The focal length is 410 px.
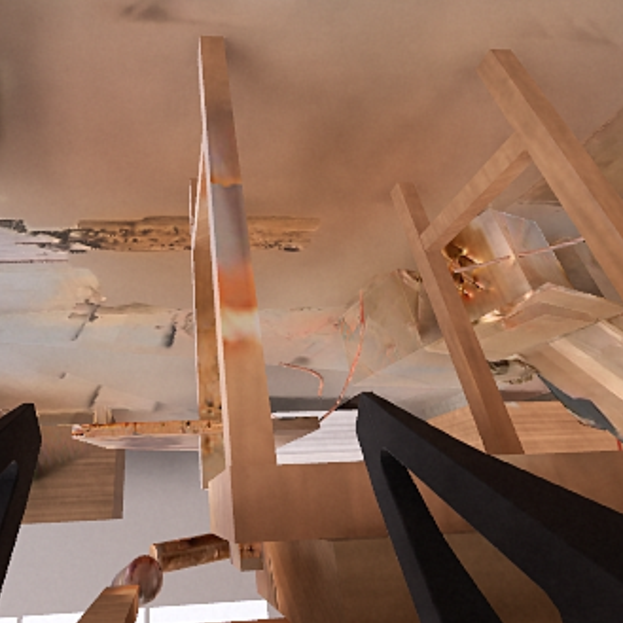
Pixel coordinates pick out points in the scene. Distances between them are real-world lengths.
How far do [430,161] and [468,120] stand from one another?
0.395ft

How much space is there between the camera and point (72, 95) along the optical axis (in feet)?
2.044

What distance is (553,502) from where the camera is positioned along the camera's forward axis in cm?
7.7

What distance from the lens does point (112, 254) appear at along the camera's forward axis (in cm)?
109.6

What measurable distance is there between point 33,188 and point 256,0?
63.9cm

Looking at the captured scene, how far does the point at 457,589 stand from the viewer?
102mm

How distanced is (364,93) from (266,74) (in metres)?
0.205

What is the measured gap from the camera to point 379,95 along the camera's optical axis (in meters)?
0.824

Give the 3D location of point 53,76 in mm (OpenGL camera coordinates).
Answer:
(-463, 425, -581)

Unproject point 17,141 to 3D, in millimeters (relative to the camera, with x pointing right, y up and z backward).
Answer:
(-614, 358, -670)

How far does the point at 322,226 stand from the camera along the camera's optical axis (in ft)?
3.916

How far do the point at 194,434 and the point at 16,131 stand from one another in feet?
2.258

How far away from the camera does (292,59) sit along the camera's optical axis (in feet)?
2.286

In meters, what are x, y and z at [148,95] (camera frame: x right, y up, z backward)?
(-0.317, 0.416, -0.671)

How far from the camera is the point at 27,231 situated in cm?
91.7

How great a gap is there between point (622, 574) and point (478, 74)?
95.4 cm

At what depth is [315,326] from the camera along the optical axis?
6.227ft
